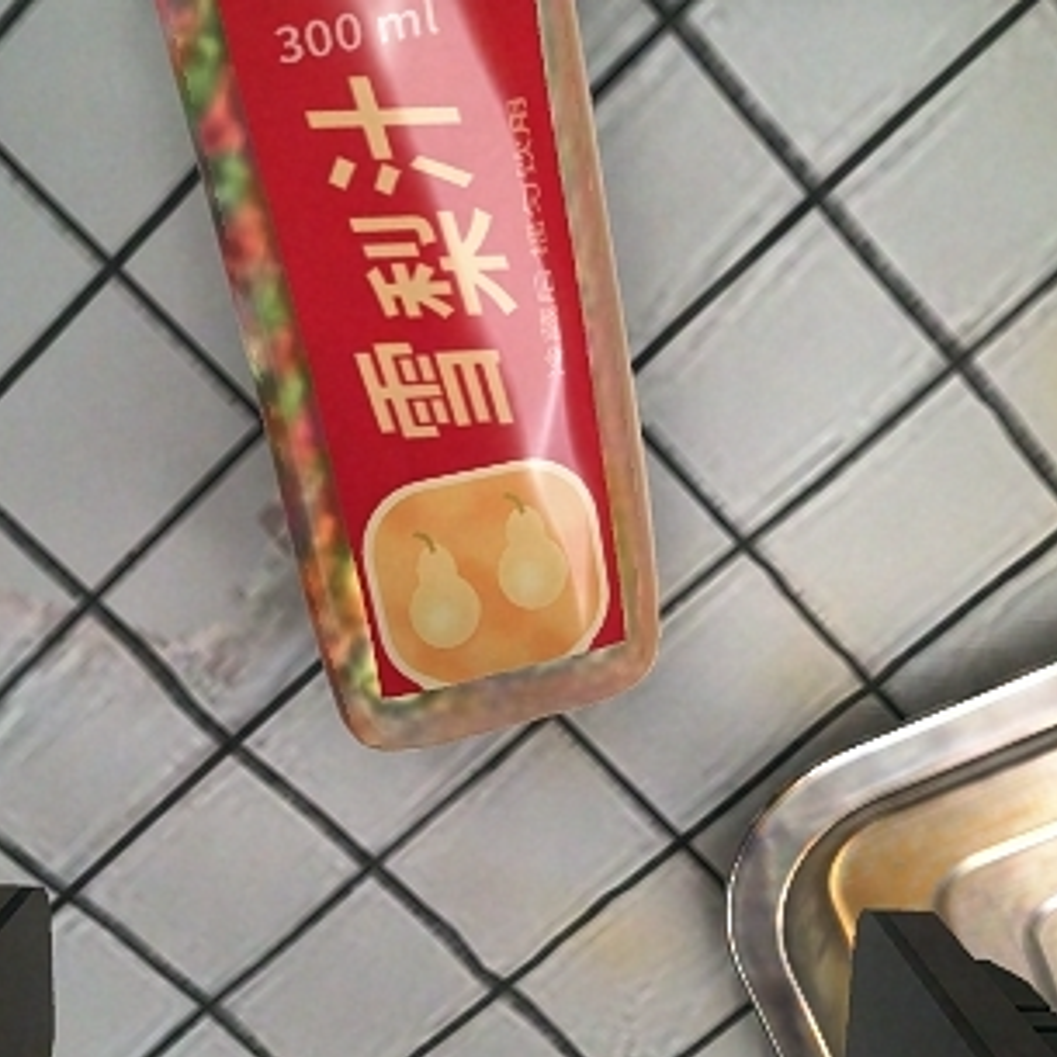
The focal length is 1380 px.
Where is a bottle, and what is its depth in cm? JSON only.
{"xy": [386, 400], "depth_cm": 20.3}
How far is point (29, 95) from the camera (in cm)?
23.0
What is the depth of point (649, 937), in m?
0.277
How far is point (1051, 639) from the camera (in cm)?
25.7
